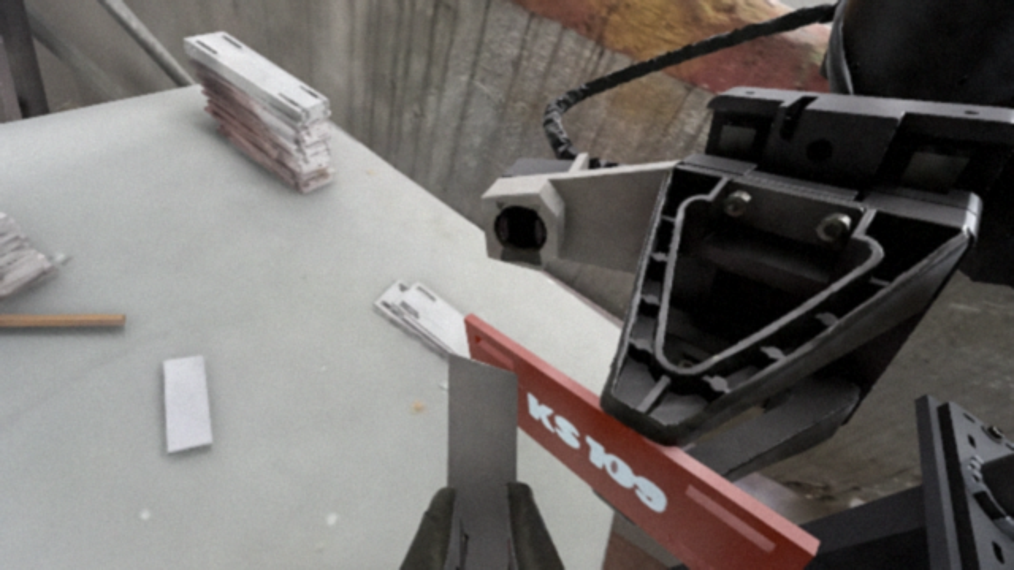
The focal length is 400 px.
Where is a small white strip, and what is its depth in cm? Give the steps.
Location: (187, 420)
Edges: (181, 357), (190, 449)
Apparent size = sqrt((190 - 181)^2 + (449 - 357)^2) = 92 px
True size: about 4.2 cm
Depth = focal length * true size / apparent size = 400 * 4.2 / 92 = 18.3 cm
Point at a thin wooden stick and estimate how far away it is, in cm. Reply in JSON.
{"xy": [53, 320], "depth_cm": 16.9}
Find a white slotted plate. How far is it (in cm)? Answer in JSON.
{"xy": [431, 314], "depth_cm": 25.4}
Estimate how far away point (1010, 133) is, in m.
0.082
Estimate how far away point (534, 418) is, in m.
0.096
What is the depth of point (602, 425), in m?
0.076
